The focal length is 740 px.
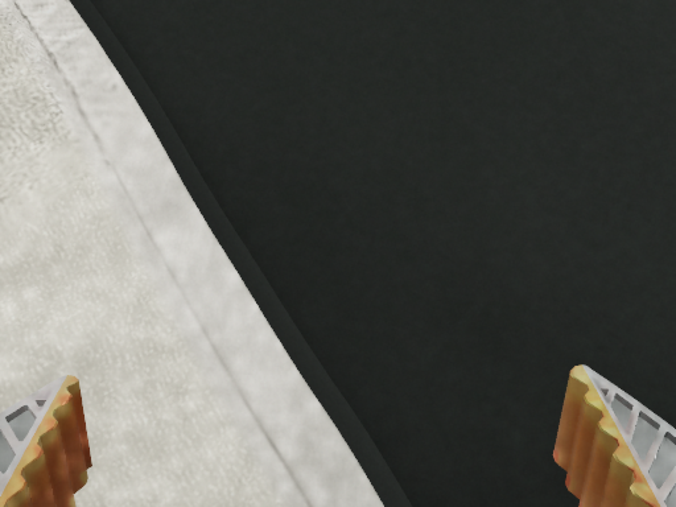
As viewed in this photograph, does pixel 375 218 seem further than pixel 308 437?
Yes

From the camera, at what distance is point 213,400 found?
170 mm

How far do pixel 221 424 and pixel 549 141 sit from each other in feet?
0.387

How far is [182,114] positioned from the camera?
0.699 ft

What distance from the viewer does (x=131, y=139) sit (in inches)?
7.85

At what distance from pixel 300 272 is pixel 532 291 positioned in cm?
5.9

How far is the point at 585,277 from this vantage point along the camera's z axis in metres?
0.189

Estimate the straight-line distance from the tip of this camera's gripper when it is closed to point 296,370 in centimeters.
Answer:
7.1

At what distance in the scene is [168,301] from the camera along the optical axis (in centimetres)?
18.0

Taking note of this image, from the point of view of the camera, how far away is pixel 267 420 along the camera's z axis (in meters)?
0.167

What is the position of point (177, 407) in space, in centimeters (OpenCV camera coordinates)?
(-3.6, 3.5, 16.9)

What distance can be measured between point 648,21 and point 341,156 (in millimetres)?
107

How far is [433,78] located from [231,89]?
2.34 inches

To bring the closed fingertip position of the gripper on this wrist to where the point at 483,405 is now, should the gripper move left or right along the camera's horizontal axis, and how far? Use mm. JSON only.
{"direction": "right", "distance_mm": 36}

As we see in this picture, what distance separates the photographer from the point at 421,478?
0.166m

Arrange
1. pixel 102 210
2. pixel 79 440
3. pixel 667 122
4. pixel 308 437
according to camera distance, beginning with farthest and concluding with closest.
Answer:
1. pixel 667 122
2. pixel 102 210
3. pixel 308 437
4. pixel 79 440

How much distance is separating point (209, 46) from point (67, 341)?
0.100 metres

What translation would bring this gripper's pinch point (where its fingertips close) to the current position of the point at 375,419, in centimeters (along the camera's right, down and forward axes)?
(1.0, 1.2, 7.1)

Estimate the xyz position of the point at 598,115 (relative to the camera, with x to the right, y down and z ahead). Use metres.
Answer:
(0.075, -0.039, 0.212)

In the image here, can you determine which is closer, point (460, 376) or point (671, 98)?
point (460, 376)

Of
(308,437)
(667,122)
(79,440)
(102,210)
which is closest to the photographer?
(79,440)

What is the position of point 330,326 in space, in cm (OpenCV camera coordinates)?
(-0.2, 1.8, 18.3)

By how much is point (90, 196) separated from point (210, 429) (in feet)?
0.225

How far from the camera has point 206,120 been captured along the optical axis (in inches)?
8.34

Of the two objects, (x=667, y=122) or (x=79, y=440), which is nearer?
(x=79, y=440)

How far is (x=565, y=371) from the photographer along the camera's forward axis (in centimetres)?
17.8

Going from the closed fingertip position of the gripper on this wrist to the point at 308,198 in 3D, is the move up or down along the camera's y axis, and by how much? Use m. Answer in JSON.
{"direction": "up", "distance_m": 0.041}
